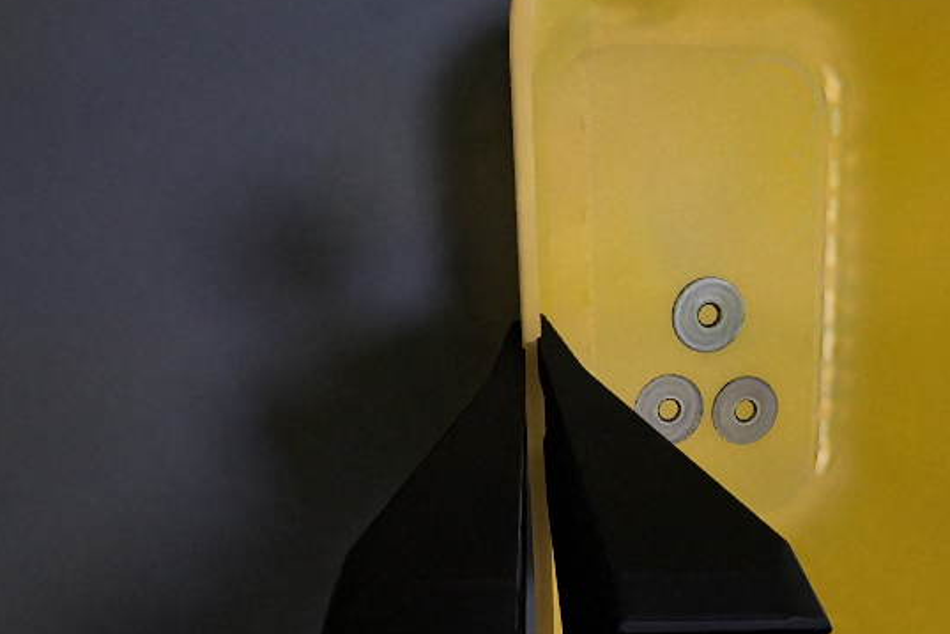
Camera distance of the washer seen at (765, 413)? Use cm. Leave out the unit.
17.3
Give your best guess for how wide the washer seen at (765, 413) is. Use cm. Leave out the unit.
3.0
